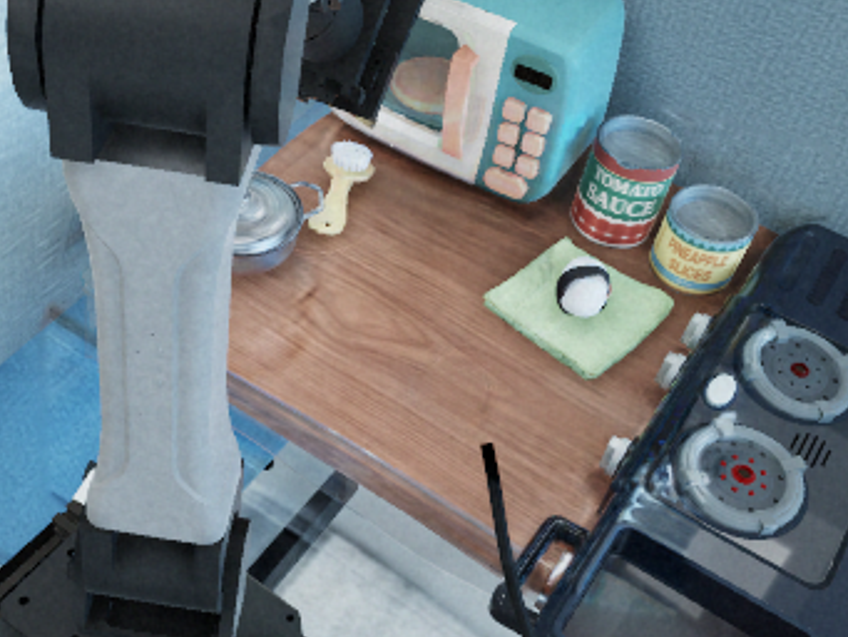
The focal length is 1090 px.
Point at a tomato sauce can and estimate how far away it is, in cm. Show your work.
Location: (635, 172)
Endpoints: (597, 243), (649, 119)
Apparent span = √((649 - 597)² + (243 - 119)²) = 134 px
Actual span ≈ 10.4 cm
Distance from the camera = focal length × actual span / apparent span = 1090 × 10.4 / 134 = 84.6 cm
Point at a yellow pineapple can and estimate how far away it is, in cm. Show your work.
Location: (677, 255)
Endpoints: (676, 291), (727, 189)
Apparent span = √((727 - 676)² + (291 - 189)²) = 114 px
Actual span ≈ 8.9 cm
Distance from the camera = focal length × actual span / apparent span = 1090 × 8.9 / 114 = 85.1 cm
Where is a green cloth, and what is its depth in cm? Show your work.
Location: (528, 304)
Endpoints: (528, 266), (636, 345)
Apparent span = √((636 - 528)² + (345 - 266)²) = 134 px
Actual span ≈ 10.5 cm
Distance from the camera = focal length × actual span / apparent span = 1090 × 10.5 / 134 = 85.4 cm
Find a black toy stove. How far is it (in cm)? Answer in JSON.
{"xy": [809, 528], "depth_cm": 69.3}
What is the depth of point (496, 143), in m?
0.881
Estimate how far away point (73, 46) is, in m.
0.349
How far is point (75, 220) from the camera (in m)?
1.032
